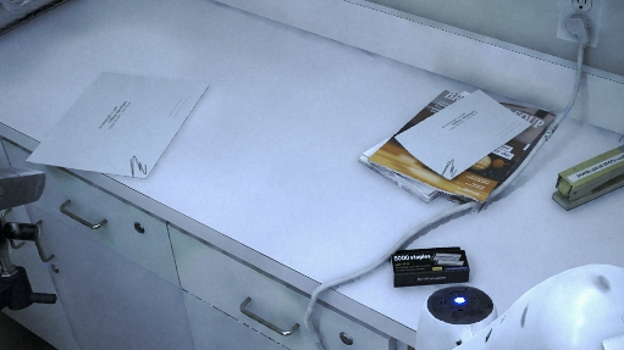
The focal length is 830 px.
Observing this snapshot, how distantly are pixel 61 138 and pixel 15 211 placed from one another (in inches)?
13.39

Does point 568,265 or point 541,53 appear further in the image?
point 541,53

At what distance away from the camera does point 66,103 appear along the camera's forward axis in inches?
64.70

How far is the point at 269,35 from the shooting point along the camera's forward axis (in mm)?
1800

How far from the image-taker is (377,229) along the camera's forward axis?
1.31 metres

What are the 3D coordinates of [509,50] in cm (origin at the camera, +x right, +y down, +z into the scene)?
(36.0, -22.7, 151.3)

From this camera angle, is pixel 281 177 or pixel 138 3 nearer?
pixel 281 177

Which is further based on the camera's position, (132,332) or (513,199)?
(132,332)

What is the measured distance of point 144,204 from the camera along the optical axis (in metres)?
1.43

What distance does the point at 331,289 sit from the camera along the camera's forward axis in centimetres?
122.5

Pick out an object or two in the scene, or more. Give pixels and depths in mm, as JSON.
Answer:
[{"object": "black box", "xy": [408, 268], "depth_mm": 1204}, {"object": "envelope", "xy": [475, 129], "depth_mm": 1453}, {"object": "magazine", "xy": [484, 175], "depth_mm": 1364}]

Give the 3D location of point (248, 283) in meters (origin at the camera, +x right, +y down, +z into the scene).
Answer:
(-0.103, 0.177, 1.364)

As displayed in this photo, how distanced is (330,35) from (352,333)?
74.4cm

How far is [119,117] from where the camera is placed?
1589 mm

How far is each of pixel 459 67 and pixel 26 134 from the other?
0.83 meters

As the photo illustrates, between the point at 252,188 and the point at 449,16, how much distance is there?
515 millimetres

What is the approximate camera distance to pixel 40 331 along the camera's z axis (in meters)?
2.15

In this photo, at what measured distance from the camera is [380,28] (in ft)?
5.50
